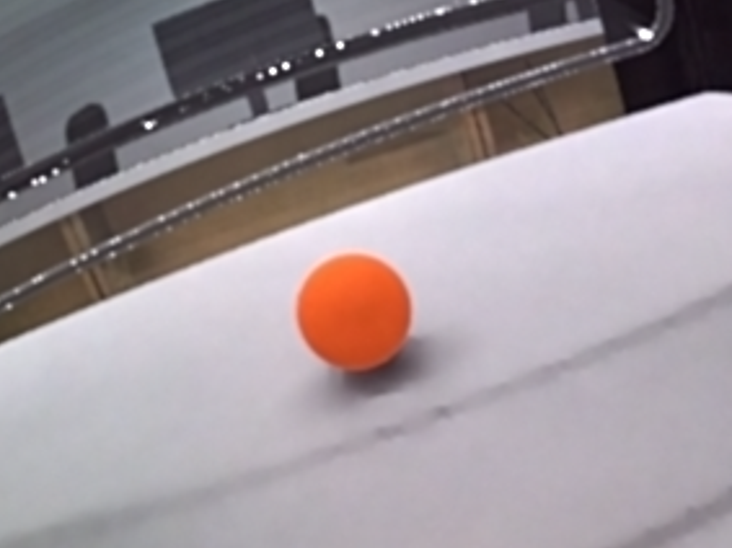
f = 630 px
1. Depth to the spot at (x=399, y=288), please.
20.8 centimeters
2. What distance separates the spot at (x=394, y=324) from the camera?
20.4 centimeters
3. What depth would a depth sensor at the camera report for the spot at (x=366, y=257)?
21.2 centimeters
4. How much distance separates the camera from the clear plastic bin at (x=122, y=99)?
22.2 centimeters
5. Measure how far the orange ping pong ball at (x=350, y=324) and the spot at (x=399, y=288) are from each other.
2.2 centimeters
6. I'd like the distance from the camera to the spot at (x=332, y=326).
20.0 centimeters
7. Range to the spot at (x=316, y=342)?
20.6 centimeters
